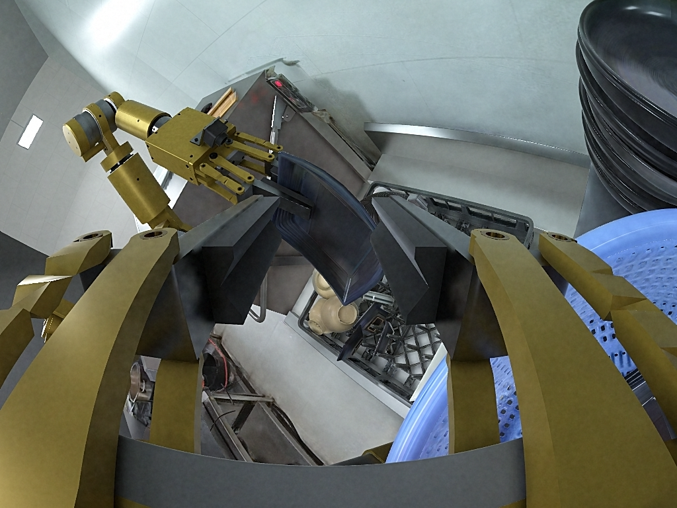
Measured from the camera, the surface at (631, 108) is 112 mm away.
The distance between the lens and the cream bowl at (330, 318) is 740 mm.
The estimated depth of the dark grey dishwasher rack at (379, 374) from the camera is 696 mm.
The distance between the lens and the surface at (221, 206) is 738 mm.
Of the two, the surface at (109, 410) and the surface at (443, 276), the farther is the surface at (443, 276).
